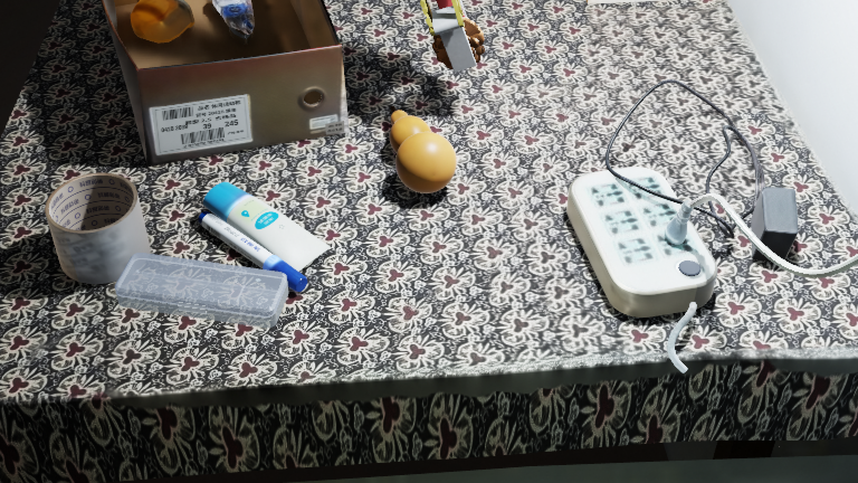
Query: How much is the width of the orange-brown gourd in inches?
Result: Probably around 2.0 in.
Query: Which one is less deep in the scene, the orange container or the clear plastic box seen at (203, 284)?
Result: The clear plastic box is in front.
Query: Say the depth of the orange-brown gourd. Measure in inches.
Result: Somewhere near 41.9 in.
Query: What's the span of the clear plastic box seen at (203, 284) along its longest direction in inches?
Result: I make the clear plastic box seen at (203, 284) about 5.6 in.
